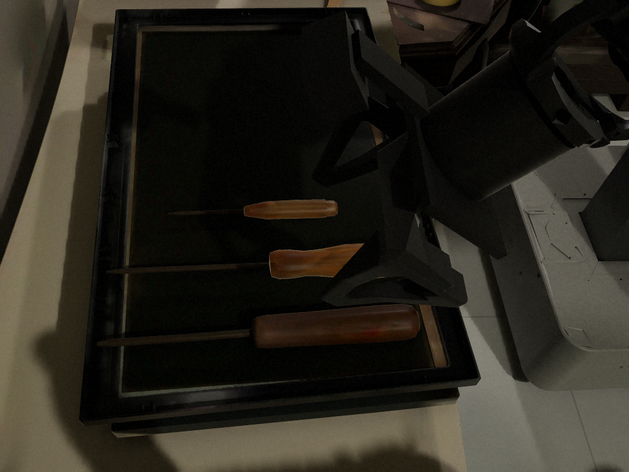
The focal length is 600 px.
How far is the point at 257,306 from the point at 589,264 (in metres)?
0.918

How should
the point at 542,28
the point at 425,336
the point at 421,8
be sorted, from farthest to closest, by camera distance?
the point at 542,28
the point at 421,8
the point at 425,336

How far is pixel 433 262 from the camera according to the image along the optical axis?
30.1cm

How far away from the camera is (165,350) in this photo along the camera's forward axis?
0.427 m

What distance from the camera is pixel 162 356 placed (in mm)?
424

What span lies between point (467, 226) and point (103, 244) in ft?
0.978

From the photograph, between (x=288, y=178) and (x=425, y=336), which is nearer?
(x=425, y=336)

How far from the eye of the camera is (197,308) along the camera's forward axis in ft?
1.470

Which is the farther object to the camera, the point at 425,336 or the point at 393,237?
the point at 425,336

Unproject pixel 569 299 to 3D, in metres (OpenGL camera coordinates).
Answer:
(0.472, -0.118, -1.113)

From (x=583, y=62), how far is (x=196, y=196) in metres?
1.474

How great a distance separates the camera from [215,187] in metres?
0.518

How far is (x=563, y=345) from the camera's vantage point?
42.47 inches

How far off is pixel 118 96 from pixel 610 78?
1558mm

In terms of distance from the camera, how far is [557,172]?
1.300 m

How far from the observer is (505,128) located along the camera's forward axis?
27.9 centimetres

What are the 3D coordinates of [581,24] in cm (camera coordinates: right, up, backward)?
(10.7, 8.4, -24.1)
